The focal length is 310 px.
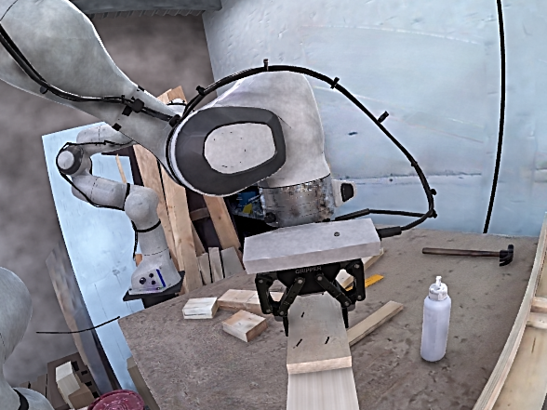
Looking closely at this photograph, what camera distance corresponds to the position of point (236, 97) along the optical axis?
30.0cm

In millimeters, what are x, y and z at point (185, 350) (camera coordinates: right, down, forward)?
(-226, 385, 742)

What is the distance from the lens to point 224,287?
1096 millimetres

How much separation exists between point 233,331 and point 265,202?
543 mm

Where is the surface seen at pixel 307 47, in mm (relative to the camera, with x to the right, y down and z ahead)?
(199, -862, 1570)

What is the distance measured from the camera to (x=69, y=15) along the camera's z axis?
211mm

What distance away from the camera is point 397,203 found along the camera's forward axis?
1419 millimetres

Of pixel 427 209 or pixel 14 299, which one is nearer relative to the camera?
pixel 14 299

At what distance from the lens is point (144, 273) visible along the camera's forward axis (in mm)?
1101

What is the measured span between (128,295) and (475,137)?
1492mm

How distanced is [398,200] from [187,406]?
1.243m

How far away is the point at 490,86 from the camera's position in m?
0.927

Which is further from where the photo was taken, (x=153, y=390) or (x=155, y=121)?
(x=153, y=390)

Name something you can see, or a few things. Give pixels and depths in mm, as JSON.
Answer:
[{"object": "narrow pale wooden strip", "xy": [355, 330], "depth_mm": 694}, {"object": "whitish wooden block", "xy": [193, 307], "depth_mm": 906}, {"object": "white bottle", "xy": [429, 350], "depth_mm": 529}]

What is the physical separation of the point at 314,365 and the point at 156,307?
0.825 metres

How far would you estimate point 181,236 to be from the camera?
1544 mm

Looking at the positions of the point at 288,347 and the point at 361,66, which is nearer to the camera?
the point at 288,347

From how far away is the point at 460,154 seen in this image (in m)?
1.110
